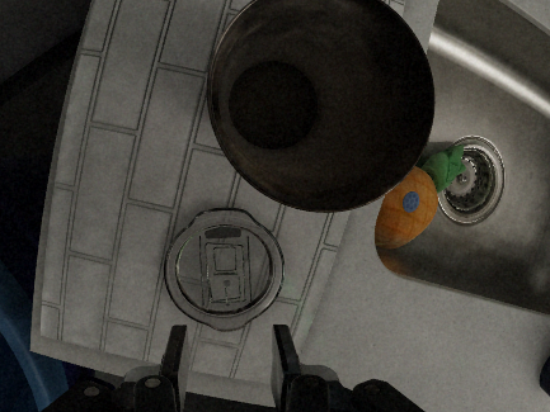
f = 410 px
what is distance of the tumbler seen at (355,131) to the camera -> 21.3 cm.
what is distance of the point at (132,148) to the camera -> 27.1 cm.
what is distance of the point at (421,189) to the camera -> 40.2 cm.
what is distance of the point at (441,74) to the camera -> 45.5 cm.
what is distance of the point at (415,261) to the camera -> 45.2 cm.
what is distance of the point at (449,221) to the camera -> 49.9 cm.
If you measured from the camera, how much farther would the point at (464,15) be than the point at (294,282)? -> 7.8 cm.
What's the straight distance from the point at (441,74) over to the tumbler seen at (355,131)? -> 31.5 cm.
